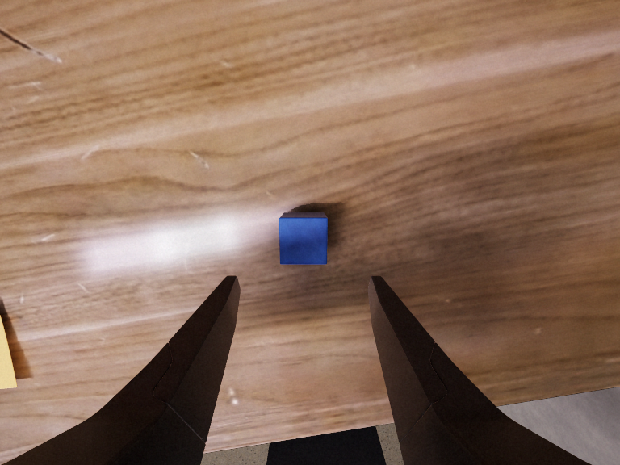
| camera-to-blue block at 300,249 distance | 0.140 m |
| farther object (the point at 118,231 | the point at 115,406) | the point at 118,231 |
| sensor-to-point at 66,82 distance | 0.148 m |
